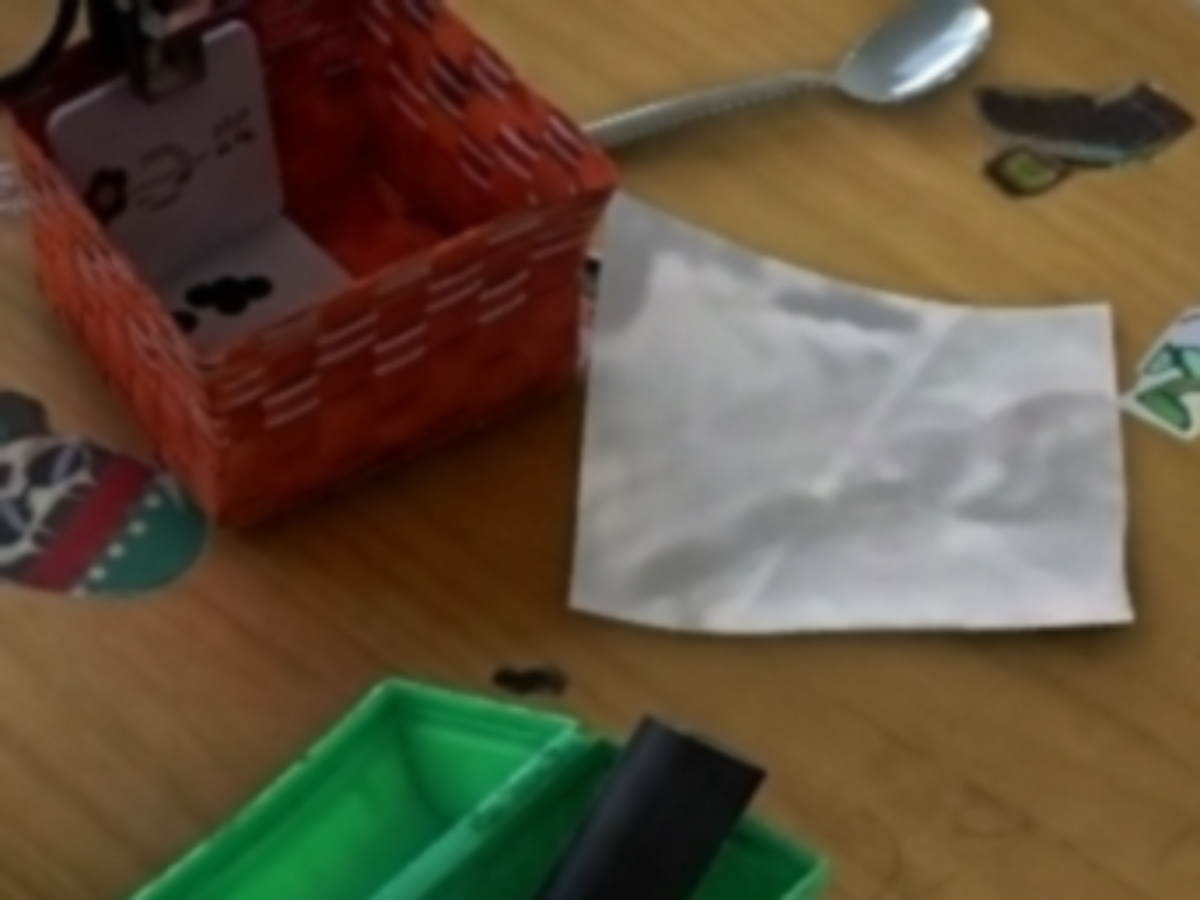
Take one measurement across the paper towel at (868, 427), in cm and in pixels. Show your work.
Physical size ≈ 15.6 cm
Edges: (585, 404), (1122, 449)
Size in pixels = √((1122 − 585)² + (449 − 404)²) = 539 px
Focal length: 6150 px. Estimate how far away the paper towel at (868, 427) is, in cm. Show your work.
Distance from the camera = focal length × physical size / size in pixels = 6150 × 15.6 / 539 = 178.0 cm
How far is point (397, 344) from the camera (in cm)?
171.9
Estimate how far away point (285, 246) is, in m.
1.800
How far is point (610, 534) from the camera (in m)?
1.738
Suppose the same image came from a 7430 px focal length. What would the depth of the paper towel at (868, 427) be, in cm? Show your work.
Distance from the camera = focal length × physical size / size in pixels = 7430 × 15.6 / 539 = 215.0 cm
